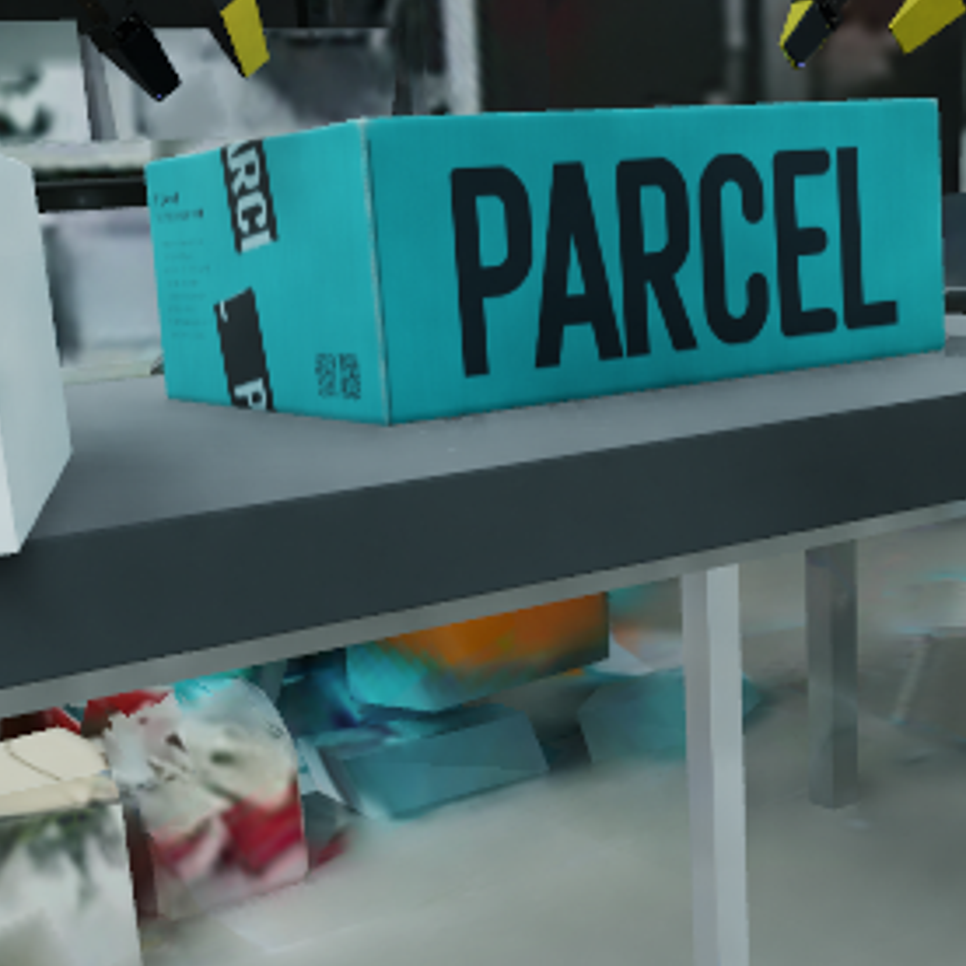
Please work out how wide the teal shoebox is.
=> The real width of the teal shoebox is roughly 5.9 inches.
Could you tell me how long the teal shoebox is in the real world?
=> The length of the teal shoebox is about 19.1 inches.
Please tell me the depth of the teal shoebox as seen from the camera.
=> The picture puts the teal shoebox at a depth of 35.6 inches.
